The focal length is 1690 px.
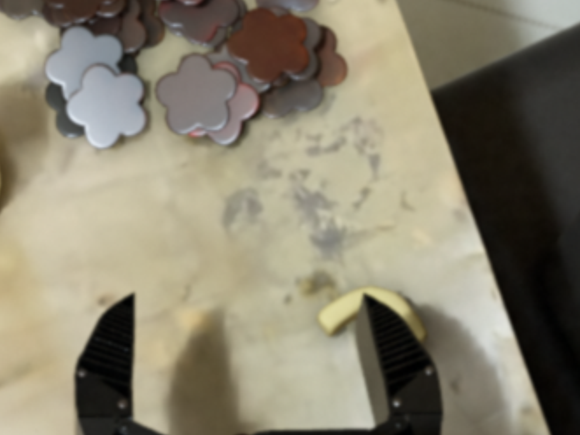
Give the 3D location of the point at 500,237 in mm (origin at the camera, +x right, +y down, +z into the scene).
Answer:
(148, 14, 1197)

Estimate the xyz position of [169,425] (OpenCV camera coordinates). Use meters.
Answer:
(-0.058, 0.100, 0.813)

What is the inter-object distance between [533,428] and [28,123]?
0.291 m

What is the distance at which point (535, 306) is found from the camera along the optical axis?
118.6 centimetres

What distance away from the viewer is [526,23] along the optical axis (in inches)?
58.98

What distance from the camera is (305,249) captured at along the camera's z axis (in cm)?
83.5

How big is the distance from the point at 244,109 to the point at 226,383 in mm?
135

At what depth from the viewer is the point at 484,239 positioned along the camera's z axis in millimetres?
1199

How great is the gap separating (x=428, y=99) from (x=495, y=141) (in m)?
0.365

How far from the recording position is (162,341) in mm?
823

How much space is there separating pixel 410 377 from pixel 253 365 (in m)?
0.153

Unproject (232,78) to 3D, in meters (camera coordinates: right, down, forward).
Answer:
(-0.029, -0.069, 0.838)

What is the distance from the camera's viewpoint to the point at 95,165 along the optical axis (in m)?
0.843

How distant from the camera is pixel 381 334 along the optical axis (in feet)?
2.282

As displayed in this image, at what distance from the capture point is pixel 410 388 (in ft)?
2.229

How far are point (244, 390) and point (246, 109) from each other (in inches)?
5.43

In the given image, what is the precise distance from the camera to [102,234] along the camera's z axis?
835 millimetres
